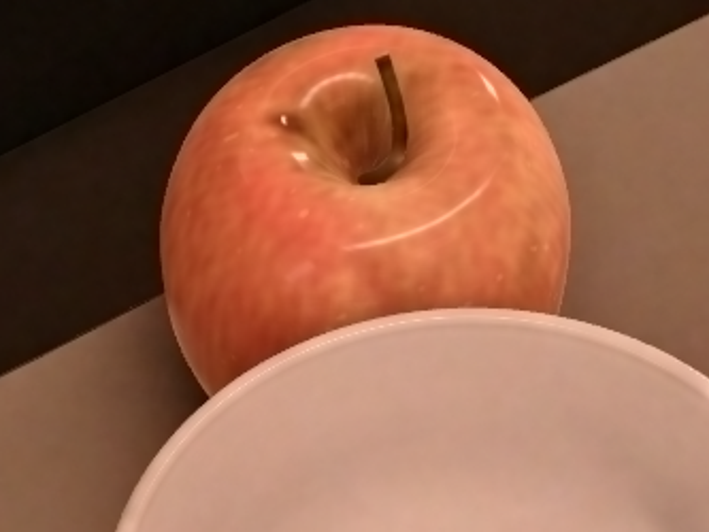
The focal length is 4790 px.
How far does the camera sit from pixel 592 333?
0.87 meters

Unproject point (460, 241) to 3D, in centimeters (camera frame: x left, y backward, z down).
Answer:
(-2.0, -88.4, -0.5)

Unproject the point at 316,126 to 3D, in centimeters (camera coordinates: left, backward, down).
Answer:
(0.7, -90.2, -2.6)

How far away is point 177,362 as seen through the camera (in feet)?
3.13

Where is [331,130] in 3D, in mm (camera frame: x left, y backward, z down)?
(4, -904, -26)

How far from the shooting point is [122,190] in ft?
4.21

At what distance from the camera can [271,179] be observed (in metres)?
0.89

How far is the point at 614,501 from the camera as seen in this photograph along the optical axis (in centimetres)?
88.6

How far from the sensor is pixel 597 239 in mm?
970

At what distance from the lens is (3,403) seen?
947 millimetres

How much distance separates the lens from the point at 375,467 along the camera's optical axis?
0.89 metres

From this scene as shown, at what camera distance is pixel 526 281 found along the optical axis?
89.5 centimetres
